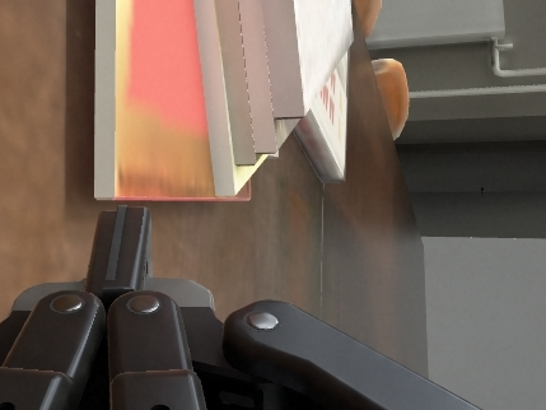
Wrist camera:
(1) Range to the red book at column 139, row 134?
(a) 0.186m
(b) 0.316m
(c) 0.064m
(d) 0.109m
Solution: b
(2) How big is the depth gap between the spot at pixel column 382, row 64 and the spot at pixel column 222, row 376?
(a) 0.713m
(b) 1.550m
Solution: b
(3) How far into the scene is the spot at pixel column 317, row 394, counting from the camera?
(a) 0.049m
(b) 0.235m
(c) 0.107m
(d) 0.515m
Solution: c
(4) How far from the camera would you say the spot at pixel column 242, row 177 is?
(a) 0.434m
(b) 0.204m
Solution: a
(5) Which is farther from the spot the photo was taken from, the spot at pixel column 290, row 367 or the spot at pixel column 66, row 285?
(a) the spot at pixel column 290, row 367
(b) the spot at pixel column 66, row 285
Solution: b
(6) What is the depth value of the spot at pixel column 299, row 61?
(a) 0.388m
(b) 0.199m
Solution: a
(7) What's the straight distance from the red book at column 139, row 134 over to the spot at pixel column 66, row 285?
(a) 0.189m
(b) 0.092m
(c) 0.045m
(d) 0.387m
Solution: a
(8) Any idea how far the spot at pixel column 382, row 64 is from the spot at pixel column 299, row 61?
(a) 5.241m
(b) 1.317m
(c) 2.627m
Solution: b
